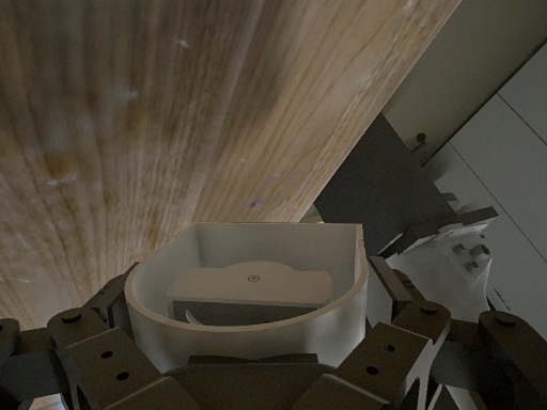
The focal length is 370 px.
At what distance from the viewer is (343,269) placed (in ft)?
0.551

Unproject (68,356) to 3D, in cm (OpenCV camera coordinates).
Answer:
(-4.5, 3.3, 8.1)

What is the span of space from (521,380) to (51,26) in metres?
0.162

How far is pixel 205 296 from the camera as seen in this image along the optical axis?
0.397ft

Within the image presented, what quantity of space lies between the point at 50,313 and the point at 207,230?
0.652 feet

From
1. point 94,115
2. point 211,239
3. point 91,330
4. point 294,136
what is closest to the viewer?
point 91,330

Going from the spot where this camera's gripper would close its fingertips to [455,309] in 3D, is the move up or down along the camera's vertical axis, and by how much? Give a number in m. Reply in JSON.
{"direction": "down", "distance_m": 0.117}

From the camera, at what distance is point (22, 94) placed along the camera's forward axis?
13.3 cm

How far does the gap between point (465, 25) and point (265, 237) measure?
1808mm

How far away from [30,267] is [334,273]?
0.612 feet

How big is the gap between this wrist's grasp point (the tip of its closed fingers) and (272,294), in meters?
0.036

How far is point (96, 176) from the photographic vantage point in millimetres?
184

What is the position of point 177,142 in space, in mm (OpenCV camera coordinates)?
(-48, -32, 187)

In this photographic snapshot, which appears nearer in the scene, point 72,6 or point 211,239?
point 72,6

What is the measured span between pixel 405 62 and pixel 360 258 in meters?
0.134

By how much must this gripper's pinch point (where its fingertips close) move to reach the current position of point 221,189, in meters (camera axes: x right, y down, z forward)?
(-0.028, -0.040, 0.084)

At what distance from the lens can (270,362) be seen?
0.087 m

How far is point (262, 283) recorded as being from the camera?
0.420ft

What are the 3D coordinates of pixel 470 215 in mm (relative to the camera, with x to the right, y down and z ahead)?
(316, 16, 591)

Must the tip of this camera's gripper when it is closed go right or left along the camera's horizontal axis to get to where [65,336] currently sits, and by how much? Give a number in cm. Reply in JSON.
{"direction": "left", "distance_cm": 4.7}

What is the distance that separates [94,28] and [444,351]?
0.486 ft

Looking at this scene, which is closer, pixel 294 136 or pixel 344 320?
pixel 344 320

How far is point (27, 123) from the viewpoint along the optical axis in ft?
0.472

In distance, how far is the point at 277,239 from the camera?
17.0 centimetres

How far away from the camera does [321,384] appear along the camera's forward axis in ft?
0.220

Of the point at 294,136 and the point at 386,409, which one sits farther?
the point at 294,136

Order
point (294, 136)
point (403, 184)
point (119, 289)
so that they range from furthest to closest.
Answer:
point (403, 184) → point (294, 136) → point (119, 289)
